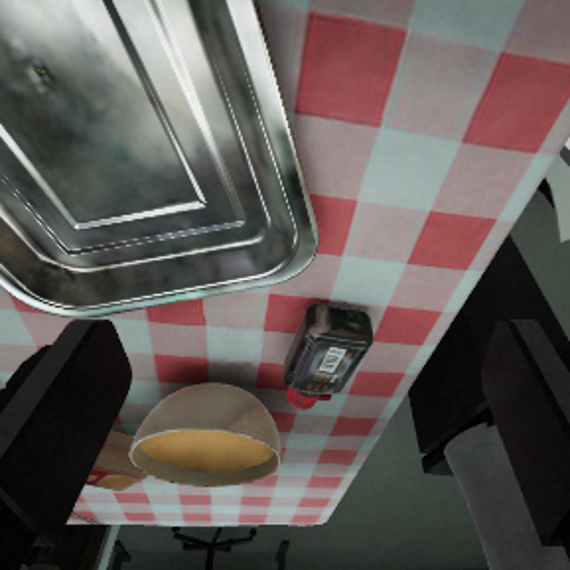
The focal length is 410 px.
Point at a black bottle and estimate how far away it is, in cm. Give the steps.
Position in the image: (340, 348)
Opposite edges: (294, 335), (358, 363)
Size in pixels = sqrt((358 - 294)^2 + (363 - 335)^2) = 70 px
Actual size ≈ 4.7 cm
Distance from the camera = focal length * actual size / size in pixels = 410 * 4.7 / 70 = 27.5 cm
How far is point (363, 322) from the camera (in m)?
0.271
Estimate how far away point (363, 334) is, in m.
0.264
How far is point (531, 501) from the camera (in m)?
0.075
